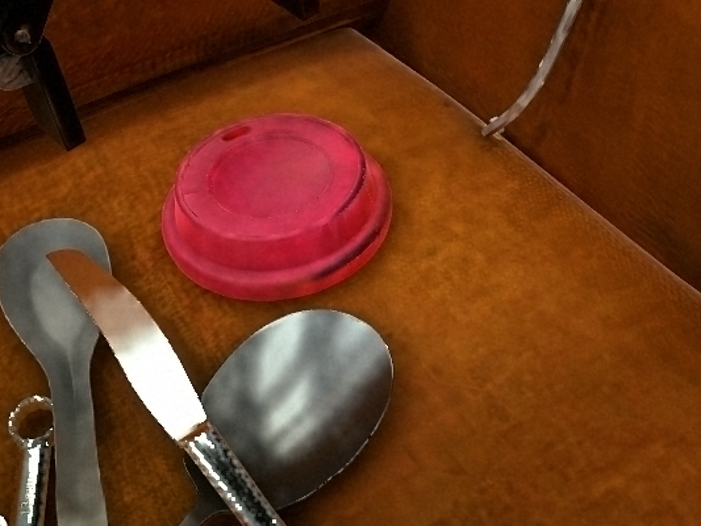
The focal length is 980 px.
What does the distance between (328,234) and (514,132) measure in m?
0.146

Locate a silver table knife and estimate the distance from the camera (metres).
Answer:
[162,363], 0.348 metres

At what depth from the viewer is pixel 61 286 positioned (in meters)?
0.398

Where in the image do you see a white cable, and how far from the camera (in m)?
[566, 23], 0.388 m

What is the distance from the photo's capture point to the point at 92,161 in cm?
46.1

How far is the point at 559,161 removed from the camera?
46.1 centimetres

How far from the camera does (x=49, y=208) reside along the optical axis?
0.439 metres

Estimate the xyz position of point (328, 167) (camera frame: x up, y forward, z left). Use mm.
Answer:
(39, 402, 9)

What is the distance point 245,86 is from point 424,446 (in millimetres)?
233

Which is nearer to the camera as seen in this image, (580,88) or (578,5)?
(578,5)

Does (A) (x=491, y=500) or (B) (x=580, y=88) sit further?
(B) (x=580, y=88)

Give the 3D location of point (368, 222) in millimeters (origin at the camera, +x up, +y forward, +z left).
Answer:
(16, 395, -7)

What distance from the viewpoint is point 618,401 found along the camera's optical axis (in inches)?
13.41

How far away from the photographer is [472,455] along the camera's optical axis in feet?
1.082

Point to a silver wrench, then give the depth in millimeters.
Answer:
(33, 451), 341 millimeters

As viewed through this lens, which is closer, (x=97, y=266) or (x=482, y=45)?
(x=97, y=266)

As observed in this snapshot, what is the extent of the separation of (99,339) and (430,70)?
0.246m

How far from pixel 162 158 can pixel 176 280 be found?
82 millimetres

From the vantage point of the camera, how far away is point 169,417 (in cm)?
33.3

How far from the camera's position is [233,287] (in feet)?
1.248
